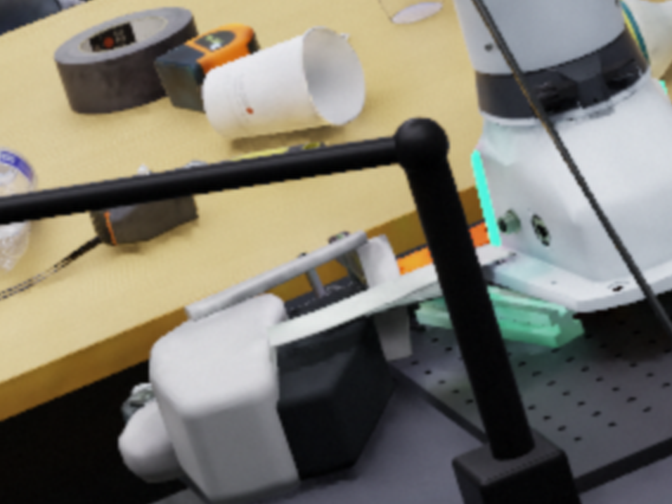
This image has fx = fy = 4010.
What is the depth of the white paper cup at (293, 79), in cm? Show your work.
True size ≈ 13.2 cm
Opposite edges: (203, 91), (364, 71)
Apparent size = √((364 - 203)² + (91 - 71)²) = 162 px
Depth = focal length × true size / apparent size = 4010 × 13.2 / 162 = 326.7 cm
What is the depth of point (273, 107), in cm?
324.1
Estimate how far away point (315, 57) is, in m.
3.295
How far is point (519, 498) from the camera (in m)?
2.493
